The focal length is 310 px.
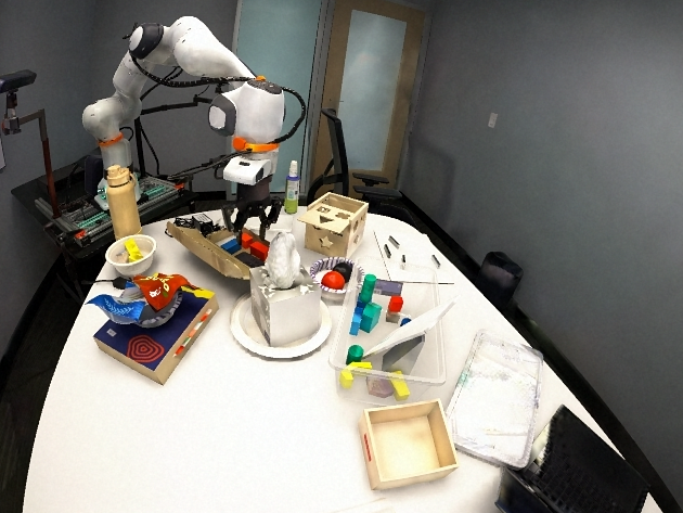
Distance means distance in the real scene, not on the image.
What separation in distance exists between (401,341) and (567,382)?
5.767 feet

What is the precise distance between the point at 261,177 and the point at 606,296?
1.816 meters

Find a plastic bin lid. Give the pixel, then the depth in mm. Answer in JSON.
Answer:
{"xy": [490, 428], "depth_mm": 477}

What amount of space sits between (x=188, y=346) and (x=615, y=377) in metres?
2.015

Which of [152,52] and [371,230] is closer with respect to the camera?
[152,52]

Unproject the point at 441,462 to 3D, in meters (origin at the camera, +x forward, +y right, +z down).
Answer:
(0.420, 0.165, 0.346)

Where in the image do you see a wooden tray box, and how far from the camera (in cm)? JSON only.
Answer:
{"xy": [421, 454], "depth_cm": 44.2}

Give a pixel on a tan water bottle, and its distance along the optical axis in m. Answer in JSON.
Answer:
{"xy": [116, 201], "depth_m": 0.706}

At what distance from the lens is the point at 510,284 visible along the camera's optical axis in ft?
6.033

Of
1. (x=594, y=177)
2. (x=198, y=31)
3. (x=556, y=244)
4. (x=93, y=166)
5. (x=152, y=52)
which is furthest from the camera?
(x=556, y=244)

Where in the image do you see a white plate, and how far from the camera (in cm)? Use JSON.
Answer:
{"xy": [245, 335], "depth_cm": 60.6}

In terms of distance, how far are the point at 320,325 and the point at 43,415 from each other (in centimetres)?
63.5

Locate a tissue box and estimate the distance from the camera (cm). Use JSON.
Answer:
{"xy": [293, 321], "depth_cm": 59.8}

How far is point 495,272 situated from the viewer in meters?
1.896

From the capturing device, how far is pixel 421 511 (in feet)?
1.173

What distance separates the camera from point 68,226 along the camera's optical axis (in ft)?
2.573

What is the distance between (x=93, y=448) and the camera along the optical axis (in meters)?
0.336

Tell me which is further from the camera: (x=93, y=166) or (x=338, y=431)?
(x=93, y=166)

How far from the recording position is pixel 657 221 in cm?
94.5

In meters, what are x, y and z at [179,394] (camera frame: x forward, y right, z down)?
(0.479, -0.299, 0.255)

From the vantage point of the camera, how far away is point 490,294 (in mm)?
1950

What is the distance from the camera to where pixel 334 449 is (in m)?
0.446

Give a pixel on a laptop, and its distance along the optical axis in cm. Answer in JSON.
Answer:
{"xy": [563, 465], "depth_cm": 38.9}
